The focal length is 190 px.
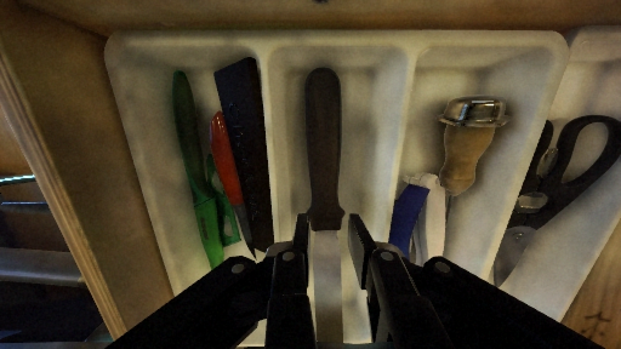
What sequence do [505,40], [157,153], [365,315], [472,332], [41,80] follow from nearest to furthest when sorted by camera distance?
[472,332] < [41,80] < [505,40] < [157,153] < [365,315]

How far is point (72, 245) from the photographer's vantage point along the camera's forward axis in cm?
11.1

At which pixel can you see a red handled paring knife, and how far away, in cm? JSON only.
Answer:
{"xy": [221, 153], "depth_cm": 17.2}

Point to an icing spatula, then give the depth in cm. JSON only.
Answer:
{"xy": [329, 221], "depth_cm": 16.9}

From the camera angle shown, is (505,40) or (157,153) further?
(157,153)

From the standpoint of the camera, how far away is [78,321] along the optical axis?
0.191 metres

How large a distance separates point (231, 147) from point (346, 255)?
0.169 metres

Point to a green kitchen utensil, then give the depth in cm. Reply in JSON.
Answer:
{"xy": [222, 206], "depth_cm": 19.4}

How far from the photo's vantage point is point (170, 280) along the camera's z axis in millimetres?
171

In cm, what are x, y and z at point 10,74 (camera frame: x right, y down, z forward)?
(-13.0, -4.3, 8.3)

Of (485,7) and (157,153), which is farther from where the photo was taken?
(157,153)

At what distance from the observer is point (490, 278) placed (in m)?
0.233

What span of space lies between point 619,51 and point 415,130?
0.137 m

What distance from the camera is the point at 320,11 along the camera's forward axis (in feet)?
0.312

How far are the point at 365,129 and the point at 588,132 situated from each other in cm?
19.6

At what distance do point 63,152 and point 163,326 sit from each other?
0.116 metres

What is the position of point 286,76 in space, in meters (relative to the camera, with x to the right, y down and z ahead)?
(-0.020, -0.081, 0.159)

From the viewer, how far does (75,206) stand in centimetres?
10.6

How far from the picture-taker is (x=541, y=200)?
0.201 metres

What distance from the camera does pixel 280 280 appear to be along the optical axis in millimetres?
64
